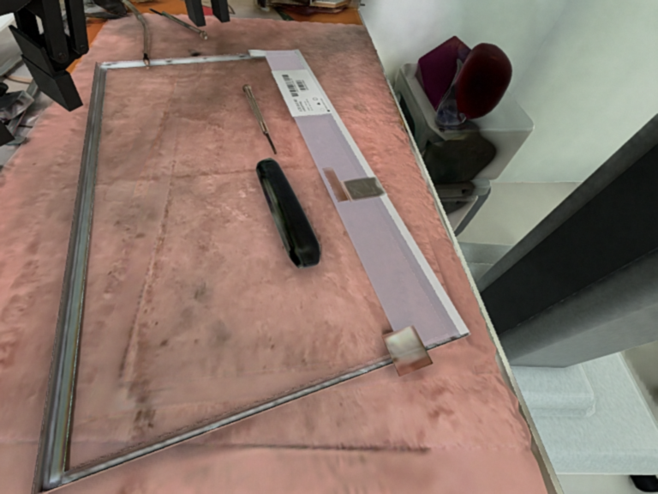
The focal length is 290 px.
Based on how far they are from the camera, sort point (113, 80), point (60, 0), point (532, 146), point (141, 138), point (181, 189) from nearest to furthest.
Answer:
point (181, 189)
point (141, 138)
point (113, 80)
point (60, 0)
point (532, 146)

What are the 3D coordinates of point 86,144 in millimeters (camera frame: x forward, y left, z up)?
(211, 175, 74)

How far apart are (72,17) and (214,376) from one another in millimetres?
170

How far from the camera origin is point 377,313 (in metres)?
0.162

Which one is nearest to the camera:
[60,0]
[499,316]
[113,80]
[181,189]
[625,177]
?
[181,189]

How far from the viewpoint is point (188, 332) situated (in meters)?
0.148

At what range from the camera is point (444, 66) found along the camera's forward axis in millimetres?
754

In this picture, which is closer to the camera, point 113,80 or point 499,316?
point 113,80

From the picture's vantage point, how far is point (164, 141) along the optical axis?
22.6cm

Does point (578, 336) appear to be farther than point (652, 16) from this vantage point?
No

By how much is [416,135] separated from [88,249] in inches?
28.23

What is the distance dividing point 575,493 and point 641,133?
0.898 meters

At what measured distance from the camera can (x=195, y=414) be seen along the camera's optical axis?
0.129 metres

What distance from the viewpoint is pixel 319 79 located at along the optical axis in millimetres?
297

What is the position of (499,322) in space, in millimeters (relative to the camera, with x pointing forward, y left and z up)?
(528, -305, -135)

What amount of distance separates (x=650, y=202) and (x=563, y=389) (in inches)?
15.63

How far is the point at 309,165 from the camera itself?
22.4 cm

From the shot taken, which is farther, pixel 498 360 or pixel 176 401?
pixel 498 360

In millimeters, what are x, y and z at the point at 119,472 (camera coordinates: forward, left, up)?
(116, 83, -89)

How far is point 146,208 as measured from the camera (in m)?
0.189

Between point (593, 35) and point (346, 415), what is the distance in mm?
1292

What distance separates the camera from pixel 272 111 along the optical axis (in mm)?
260

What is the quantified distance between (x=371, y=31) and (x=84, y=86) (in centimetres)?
78.4
